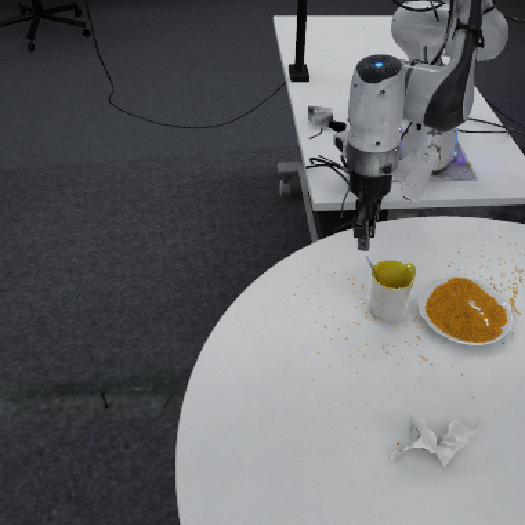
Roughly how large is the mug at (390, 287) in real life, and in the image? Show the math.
Actual size ≈ 12.2 cm
Edge pixels: (385, 321), (395, 261)
Size in the image = √((395 − 385)² + (321 − 261)²) = 61 px
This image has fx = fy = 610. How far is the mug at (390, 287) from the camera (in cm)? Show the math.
Distance from the camera = focal length × actual size / size in the image = 610 × 12.2 / 61 = 122.0 cm
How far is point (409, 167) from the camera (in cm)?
101.6
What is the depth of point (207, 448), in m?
1.001
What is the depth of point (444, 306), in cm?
125.3
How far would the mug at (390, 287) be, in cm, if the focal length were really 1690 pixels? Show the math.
Distance from the camera = focal length × actual size / size in the image = 1690 × 12.2 / 61 = 338.0 cm
